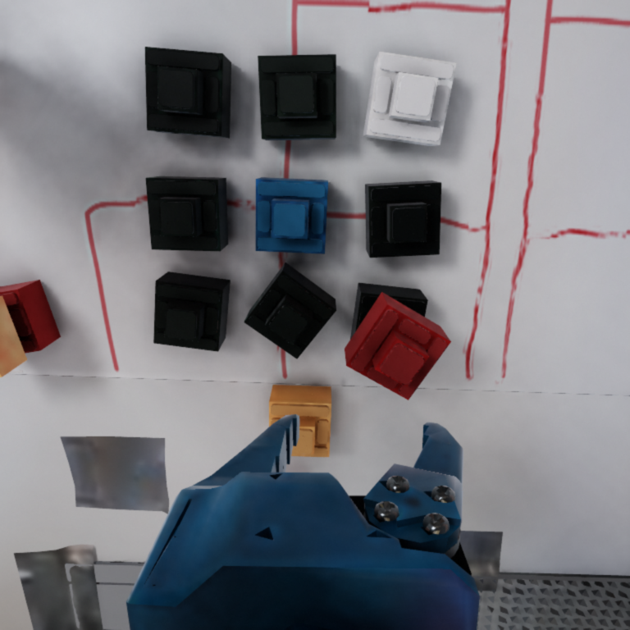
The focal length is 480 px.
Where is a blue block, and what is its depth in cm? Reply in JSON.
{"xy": [292, 206], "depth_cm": 20.3}
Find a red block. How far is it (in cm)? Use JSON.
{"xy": [379, 344], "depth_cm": 19.9}
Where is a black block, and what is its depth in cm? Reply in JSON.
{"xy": [292, 316], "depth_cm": 21.8}
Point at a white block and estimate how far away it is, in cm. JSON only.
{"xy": [417, 108], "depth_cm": 19.0}
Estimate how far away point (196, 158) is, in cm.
22.7
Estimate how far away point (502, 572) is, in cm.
30.1
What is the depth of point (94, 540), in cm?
29.9
